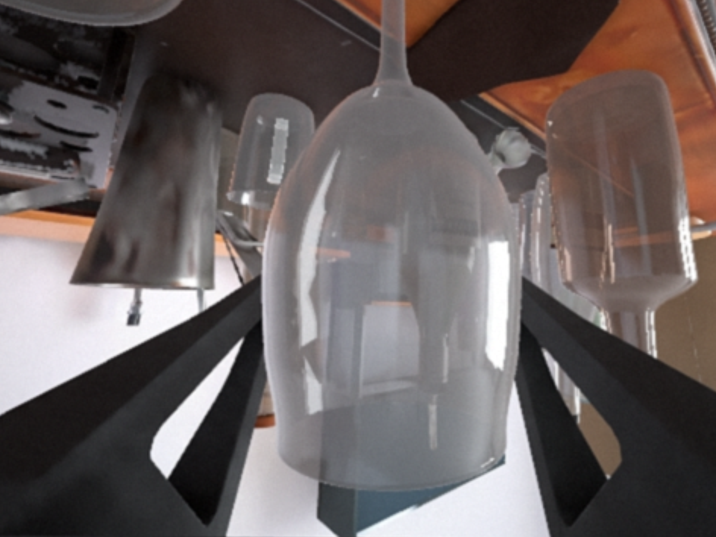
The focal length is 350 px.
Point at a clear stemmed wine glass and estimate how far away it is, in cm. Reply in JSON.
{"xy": [345, 232], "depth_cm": 7.6}
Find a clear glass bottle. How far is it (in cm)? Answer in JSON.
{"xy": [627, 241], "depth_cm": 22.6}
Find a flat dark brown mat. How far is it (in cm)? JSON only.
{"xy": [457, 52], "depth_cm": 23.4}
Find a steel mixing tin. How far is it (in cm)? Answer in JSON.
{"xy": [147, 191], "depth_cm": 25.3}
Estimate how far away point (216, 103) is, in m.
0.308
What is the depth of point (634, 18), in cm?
21.1
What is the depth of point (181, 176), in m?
0.267
